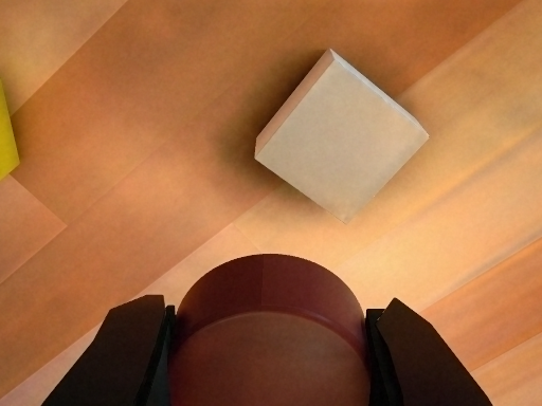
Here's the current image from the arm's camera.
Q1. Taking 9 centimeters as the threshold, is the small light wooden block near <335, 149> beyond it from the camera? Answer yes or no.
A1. yes

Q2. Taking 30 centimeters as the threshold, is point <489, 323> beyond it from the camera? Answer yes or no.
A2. no

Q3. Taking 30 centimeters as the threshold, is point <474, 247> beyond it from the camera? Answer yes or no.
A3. no

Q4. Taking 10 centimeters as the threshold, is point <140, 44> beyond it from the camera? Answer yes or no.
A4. yes

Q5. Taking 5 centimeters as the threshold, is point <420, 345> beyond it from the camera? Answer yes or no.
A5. yes

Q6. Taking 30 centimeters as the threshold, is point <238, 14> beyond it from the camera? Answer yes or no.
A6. no

